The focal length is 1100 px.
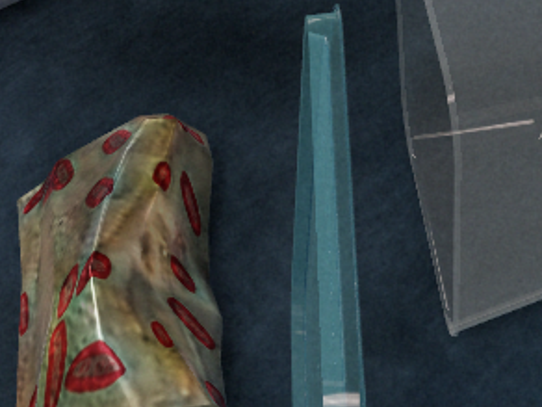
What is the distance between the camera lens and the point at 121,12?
553mm

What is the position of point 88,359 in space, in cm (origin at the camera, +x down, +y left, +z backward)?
(5.5, 6.4, -38.4)

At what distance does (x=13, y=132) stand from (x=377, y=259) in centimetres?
19.8

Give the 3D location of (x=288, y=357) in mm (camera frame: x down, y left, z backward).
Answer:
(59, -7, -421)

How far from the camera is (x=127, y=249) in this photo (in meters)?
0.409

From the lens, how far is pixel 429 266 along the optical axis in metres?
0.425

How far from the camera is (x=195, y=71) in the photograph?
517mm

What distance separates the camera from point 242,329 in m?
0.434

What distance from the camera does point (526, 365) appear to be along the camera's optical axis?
15.43 inches

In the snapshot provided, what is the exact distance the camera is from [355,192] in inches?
17.88

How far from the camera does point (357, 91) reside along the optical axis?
48.2cm

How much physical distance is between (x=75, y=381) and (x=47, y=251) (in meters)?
0.078

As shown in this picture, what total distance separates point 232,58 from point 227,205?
0.081 meters

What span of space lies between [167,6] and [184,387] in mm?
234
